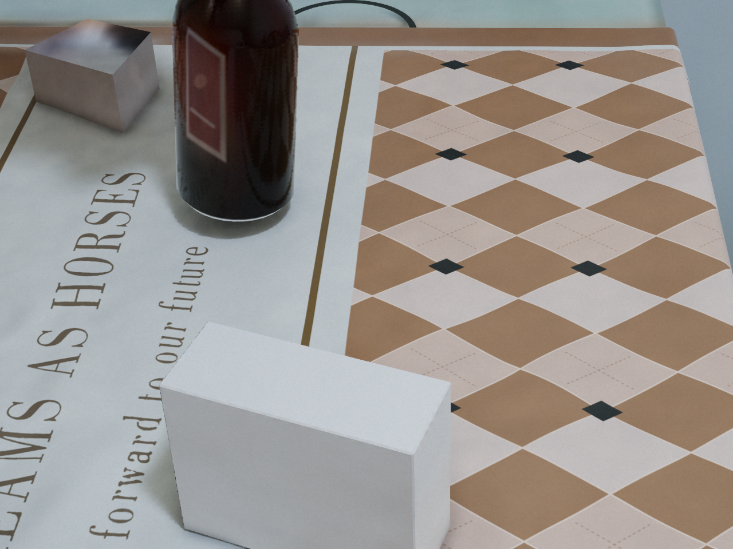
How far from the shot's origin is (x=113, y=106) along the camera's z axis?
923 millimetres

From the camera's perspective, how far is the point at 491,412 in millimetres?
702

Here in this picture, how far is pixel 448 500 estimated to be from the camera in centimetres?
62.5

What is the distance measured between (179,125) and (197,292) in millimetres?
101

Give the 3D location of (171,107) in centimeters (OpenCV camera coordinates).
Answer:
(-14.0, -12.0, 95.9)

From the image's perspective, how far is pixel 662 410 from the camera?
0.698m

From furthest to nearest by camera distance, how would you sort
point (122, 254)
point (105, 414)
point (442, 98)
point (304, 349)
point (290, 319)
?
point (442, 98) > point (122, 254) > point (290, 319) > point (105, 414) > point (304, 349)

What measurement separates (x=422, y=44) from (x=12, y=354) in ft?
1.393

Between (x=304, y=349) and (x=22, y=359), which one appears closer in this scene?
(x=304, y=349)

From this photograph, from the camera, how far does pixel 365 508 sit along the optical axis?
581 millimetres

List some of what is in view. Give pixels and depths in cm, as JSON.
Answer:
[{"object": "small box", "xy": [82, 59], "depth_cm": 92.6}, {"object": "dark bottle", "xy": [241, 106], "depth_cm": 76.7}, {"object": "tall white box", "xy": [241, 453], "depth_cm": 59.2}]

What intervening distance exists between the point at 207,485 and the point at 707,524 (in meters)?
0.236

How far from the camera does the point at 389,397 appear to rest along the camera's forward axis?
575mm

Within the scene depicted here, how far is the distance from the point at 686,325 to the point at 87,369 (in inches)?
13.16

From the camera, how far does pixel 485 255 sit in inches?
31.81

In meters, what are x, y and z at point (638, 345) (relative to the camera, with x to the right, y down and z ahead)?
(0.151, 0.039, 0.739)

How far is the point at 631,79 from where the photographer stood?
0.960 metres

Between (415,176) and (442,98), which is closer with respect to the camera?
(415,176)
